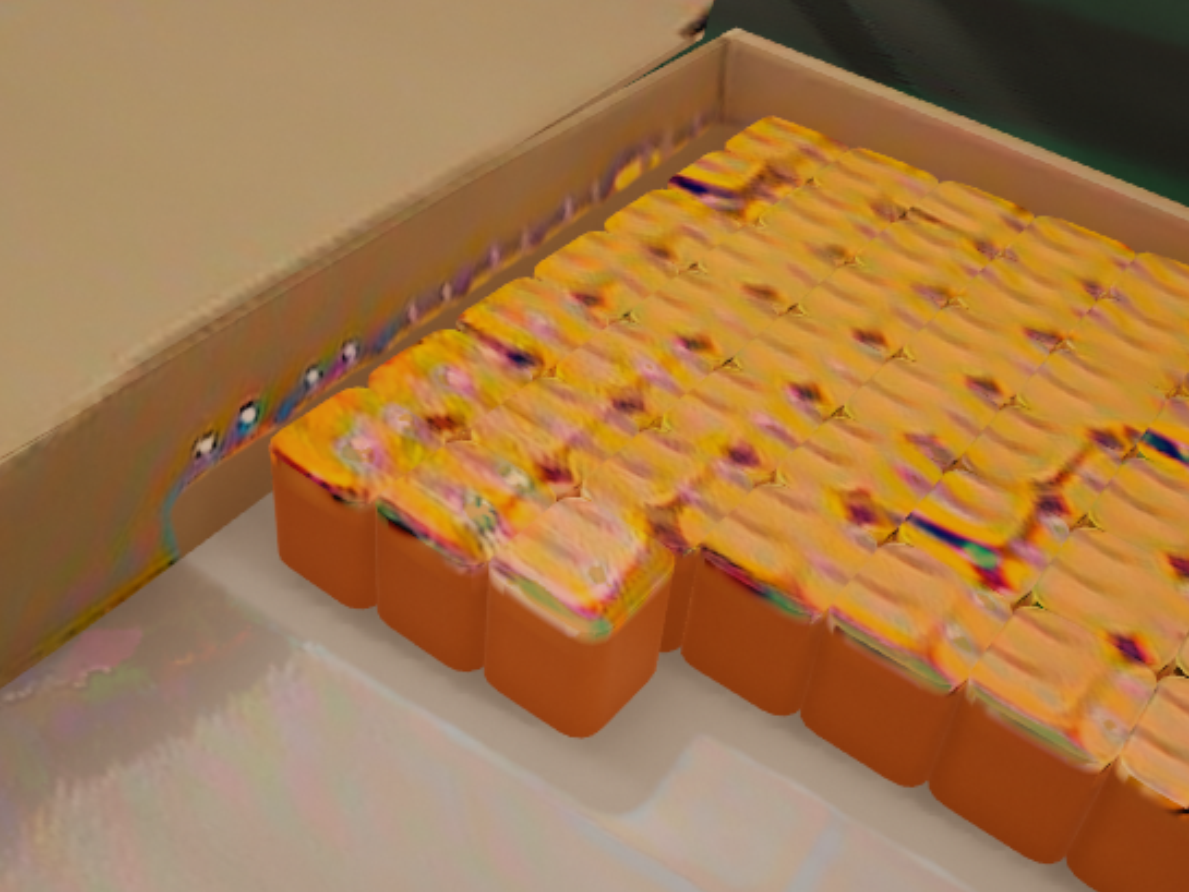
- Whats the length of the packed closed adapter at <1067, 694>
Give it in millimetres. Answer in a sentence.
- At its longest, the packed closed adapter at <1067, 694> measures roughly 45 mm.
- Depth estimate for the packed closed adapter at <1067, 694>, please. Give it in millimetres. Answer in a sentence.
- The distance from the camera to the packed closed adapter at <1067, 694> is 270 mm.
